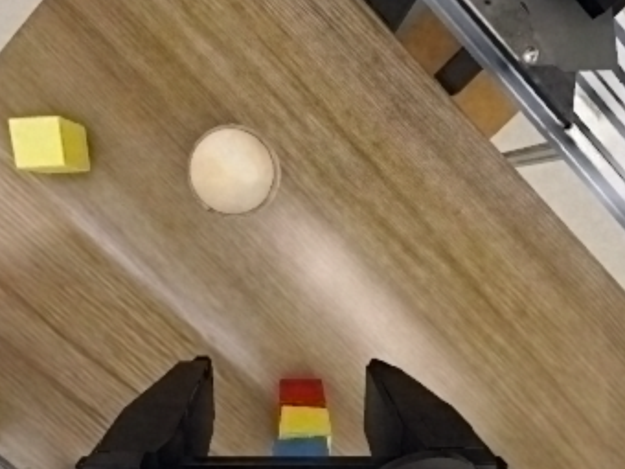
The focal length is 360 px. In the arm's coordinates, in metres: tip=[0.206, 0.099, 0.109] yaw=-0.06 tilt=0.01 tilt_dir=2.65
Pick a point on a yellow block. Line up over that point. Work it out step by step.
Yellow block: at (300, 422)
Going straight down, the gripper lands at: (287, 296)
Offset right in the picture ≈ 0.008 m
Offset up in the picture ≈ -0.064 m
Picture right, in the arm's axes = (cos(yaw), sin(yaw)) = (cos(-0.06), sin(-0.06)) = (0.998, -0.060)
Picture up, in the arm's axes = (-sin(yaw), cos(yaw)) = (0.060, 0.998)
Move = offset right * picture right + offset up * picture up = 0.008 * (0.998, -0.060) + (-0.064) * (0.060, 0.998) = (0.004, -0.064) m
New position = tip + move = (0.206, 0.099) + (0.004, -0.064) = (0.210, 0.035) m
Distance to move = sqrt(0.004^2 + (-0.064)^2) = 0.064 m
Lined up already (within 0.02 m)? 0.064 >= 0.02, so no
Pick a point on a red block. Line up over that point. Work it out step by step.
Red block: at (313, 388)
Going straight down, the gripper lands at: (287, 296)
Offset right in the picture ≈ 0.019 m
Offset up in the picture ≈ -0.061 m
Picture right, in the arm's axes = (cos(yaw), sin(yaw)) = (cos(-0.06), sin(-0.06)) = (0.998, -0.060)
Picture up, in the arm's axes = (-sin(yaw), cos(yaw)) = (0.060, 0.998)
Move = offset right * picture right + offset up * picture up = 0.019 * (0.998, -0.060) + (-0.061) * (0.060, 0.998) = (0.015, -0.062) m
New position = tip + move = (0.206, 0.099) + (0.015, -0.062) = (0.221, 0.037) m
Distance to move = sqrt(0.015^2 + (-0.062)^2) = 0.064 m
Lined up already (within 0.02 m)? 0.064 >= 0.02, so no
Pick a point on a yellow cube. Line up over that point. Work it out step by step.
Yellow cube: at (35, 144)
Going straight down, the gripper lands at: (287, 296)
Offset right in the picture ≈ -0.148 m
Offset up in the picture ≈ 0.099 m
Picture right, in the arm's axes = (cos(yaw), sin(yaw)) = (cos(-0.06), sin(-0.06)) = (0.998, -0.060)
Picture up, in the arm's axes = (-sin(yaw), cos(yaw)) = (0.060, 0.998)
Move = offset right * picture right + offset up * picture up = -0.148 * (0.998, -0.060) + 0.099 * (0.060, 0.998) = (-0.142, 0.108) m
New position = tip + move = (0.206, 0.099) + (-0.142, 0.108) = (0.064, 0.207) m
Distance to move = sqrt((-0.142)^2 + 0.108^2) = 0.178 m
Lined up already (within 0.02 m)? 0.178 >= 0.02, so no
